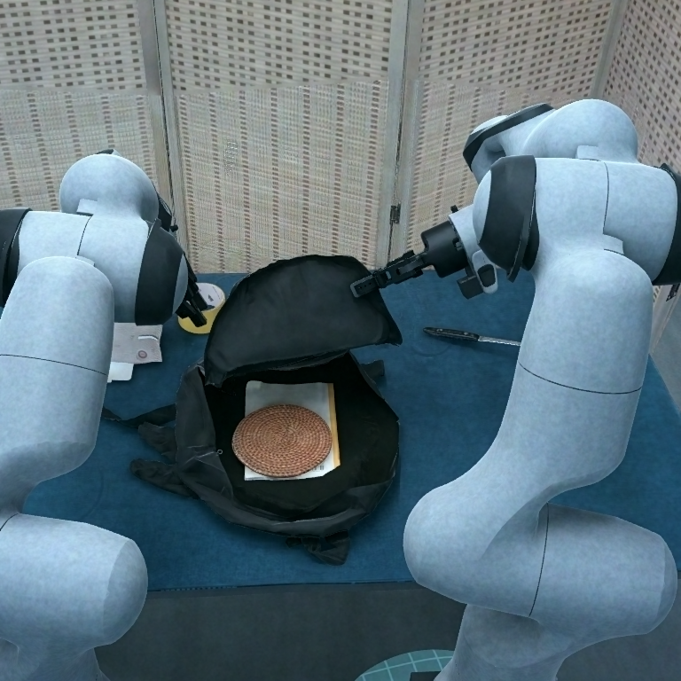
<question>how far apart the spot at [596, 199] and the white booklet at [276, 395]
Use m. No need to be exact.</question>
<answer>0.8 metres</answer>
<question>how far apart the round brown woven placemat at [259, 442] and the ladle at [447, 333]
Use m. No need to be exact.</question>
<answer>0.4 metres</answer>
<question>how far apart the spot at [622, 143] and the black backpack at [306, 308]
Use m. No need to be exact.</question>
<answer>0.6 metres</answer>
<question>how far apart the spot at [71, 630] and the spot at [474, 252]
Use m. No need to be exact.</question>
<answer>0.8 metres</answer>
